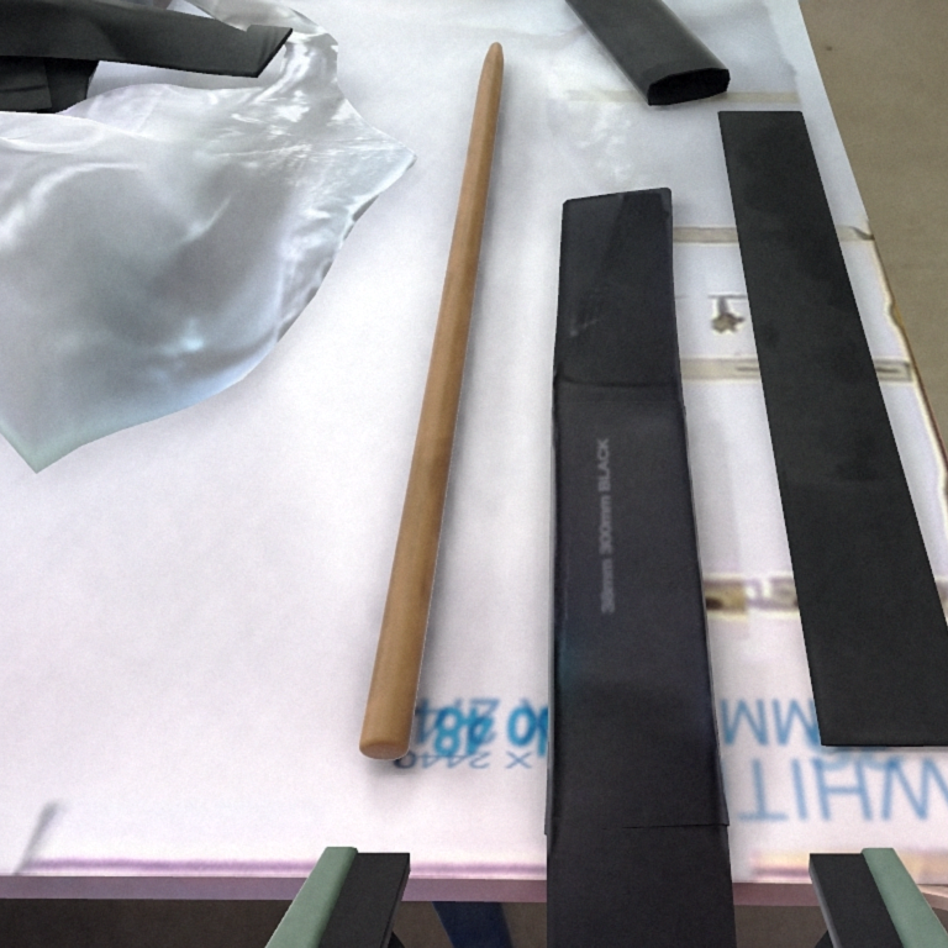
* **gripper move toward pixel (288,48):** Left: 139 mm, up: 179 mm, forward: 317 mm
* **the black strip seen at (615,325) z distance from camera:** 299 mm
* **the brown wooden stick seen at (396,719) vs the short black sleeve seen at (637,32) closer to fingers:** The brown wooden stick
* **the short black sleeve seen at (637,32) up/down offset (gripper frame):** Up: 189 mm
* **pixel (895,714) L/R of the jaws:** Right
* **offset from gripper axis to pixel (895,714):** Right: 68 mm, down: 13 mm
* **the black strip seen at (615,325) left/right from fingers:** Right: 4 mm
